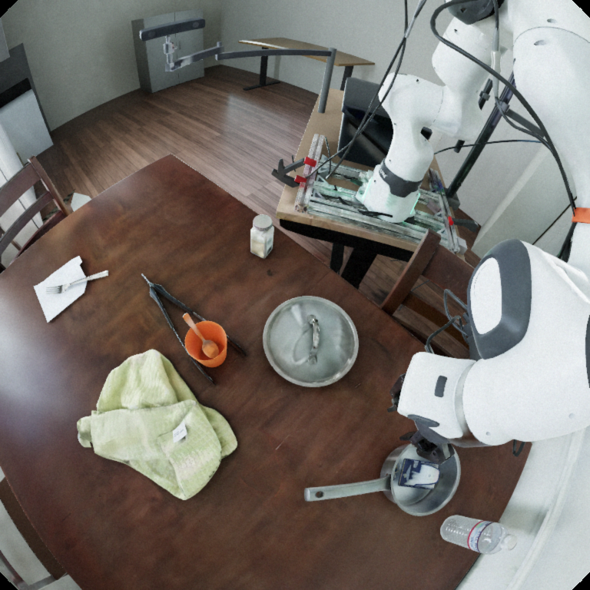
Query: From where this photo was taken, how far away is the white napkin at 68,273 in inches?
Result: The white napkin at 68,273 appears at a camera distance of 23 in.
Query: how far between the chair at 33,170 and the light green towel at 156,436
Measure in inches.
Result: The distance of the chair at 33,170 from the light green towel at 156,436 is about 38 in.
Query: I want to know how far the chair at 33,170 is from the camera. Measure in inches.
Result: The z-distance from the camera to the chair at 33,170 is 23 in.
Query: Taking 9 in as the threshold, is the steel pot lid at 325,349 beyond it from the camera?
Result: yes
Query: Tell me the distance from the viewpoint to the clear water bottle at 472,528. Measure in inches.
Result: From where the picture was taken, the clear water bottle at 472,528 is about 12 in away.
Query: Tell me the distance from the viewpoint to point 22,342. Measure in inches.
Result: From the viewpoint of this photo, point 22,342 is 19 in away.
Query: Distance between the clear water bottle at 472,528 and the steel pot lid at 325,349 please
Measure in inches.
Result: Taking depth into account, the clear water bottle at 472,528 and the steel pot lid at 325,349 are 19 in apart.
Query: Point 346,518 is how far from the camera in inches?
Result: The distance between the lens and point 346,518 is 16 in.
